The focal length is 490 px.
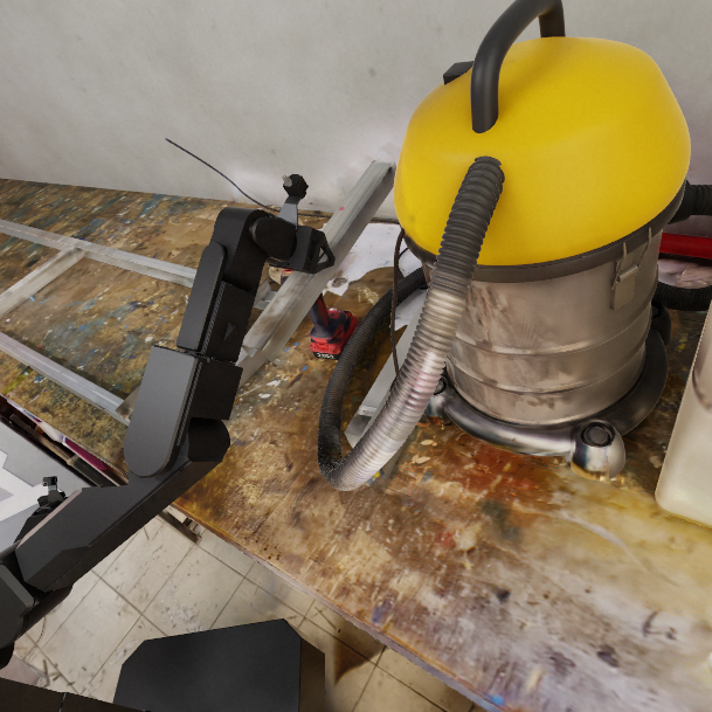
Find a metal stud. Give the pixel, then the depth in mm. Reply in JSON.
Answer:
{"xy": [290, 296], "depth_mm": 804}

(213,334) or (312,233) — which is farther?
(312,233)

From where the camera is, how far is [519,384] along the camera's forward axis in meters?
0.665

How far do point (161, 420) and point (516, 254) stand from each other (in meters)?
0.460

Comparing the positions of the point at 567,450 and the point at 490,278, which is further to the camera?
the point at 567,450

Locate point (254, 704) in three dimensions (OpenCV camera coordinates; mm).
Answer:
(-286, 976, 1361)

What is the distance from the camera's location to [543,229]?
1.553ft

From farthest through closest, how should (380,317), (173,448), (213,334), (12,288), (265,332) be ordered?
(12,288), (380,317), (265,332), (213,334), (173,448)

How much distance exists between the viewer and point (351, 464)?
1.828 feet

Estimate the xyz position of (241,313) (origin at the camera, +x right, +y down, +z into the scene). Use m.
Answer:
(-0.160, -0.058, 0.691)

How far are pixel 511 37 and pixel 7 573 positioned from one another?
35.10 inches

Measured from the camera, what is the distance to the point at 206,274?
26.17 inches

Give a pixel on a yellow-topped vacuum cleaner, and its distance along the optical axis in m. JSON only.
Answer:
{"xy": [483, 170], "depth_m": 0.460}

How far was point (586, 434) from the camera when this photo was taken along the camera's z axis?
0.687 metres

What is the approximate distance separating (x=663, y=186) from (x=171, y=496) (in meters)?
0.683

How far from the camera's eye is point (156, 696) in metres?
1.454

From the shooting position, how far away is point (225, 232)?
2.233 feet

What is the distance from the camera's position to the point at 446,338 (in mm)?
462

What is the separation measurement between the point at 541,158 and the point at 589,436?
1.332 ft
